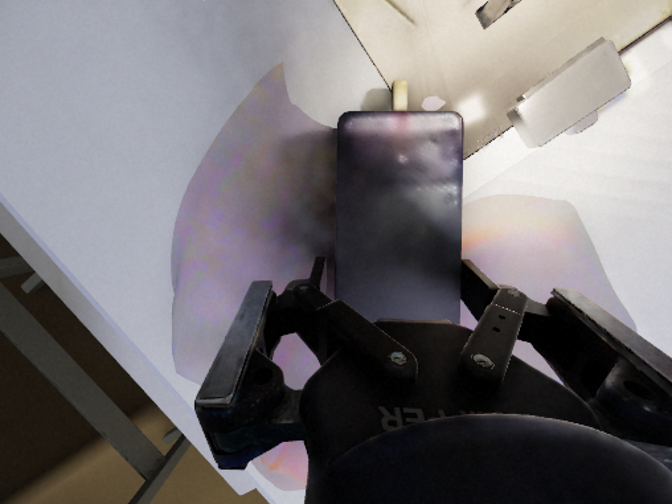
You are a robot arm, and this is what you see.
I need the actual distance from the spot at pixel (294, 220) to the grey rectangular block at (568, 103), not the on-screen one.
=> Close to 185 mm.
Distance from the spot at pixel (32, 123) to the spot at pixel (457, 250)?
=> Roughly 331 mm in a straight line.
depth check: the grey rectangular block at (568, 103) vs the spot at pixel (525, 314), which is farther
=> The grey rectangular block at (568, 103) is the more distant one.
Tell me the distance between the camera and the spot at pixel (622, 271).
=> Around 166 mm.
Camera distance of the spot at pixel (572, 232)?
=> That's 161 mm.
From this vantage point, how far off is the spot at pixel (32, 123)?
=> Looks like 187 mm.
distance the spot at pixel (622, 271) and the spot at pixel (86, 171)
=> ~412 mm
